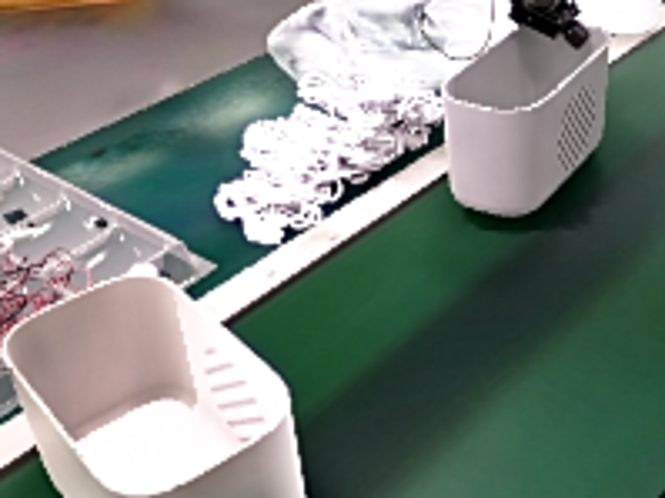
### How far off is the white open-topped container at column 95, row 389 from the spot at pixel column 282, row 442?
approximately 21.3 cm

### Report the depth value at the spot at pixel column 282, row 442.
approximately 61.1 cm

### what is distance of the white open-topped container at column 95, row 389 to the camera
approximately 77.0 cm

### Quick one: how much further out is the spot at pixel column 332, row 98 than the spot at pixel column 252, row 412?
approximately 32.1 cm

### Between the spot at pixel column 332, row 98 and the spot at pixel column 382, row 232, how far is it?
approximately 15.4 cm

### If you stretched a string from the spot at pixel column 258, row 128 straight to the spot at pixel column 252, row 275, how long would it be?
approximately 16.9 cm

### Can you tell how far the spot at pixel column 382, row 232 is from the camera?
approximately 95.5 cm

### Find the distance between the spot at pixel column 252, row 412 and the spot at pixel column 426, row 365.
approximately 16.4 cm

